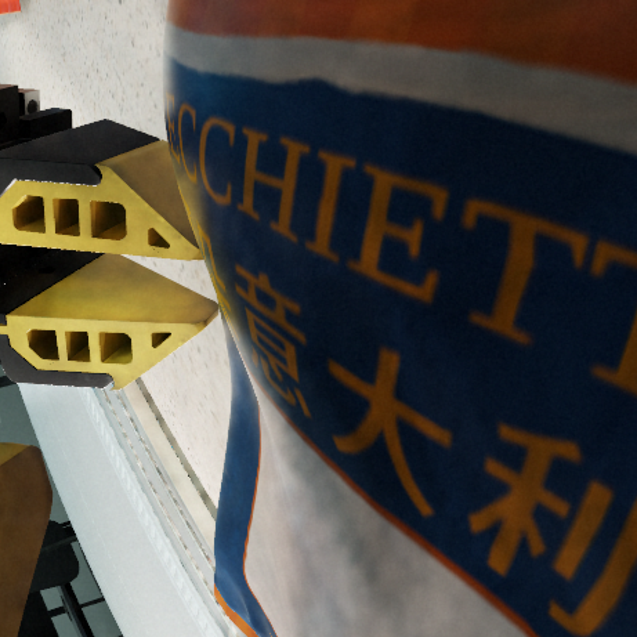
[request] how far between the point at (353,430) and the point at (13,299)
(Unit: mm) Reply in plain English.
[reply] It comes to 157 mm.
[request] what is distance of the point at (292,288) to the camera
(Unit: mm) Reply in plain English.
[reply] The depth is 65 mm.
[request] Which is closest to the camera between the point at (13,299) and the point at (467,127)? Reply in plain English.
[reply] The point at (467,127), I think.
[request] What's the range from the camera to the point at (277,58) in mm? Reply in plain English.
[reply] Estimated at 61 mm.
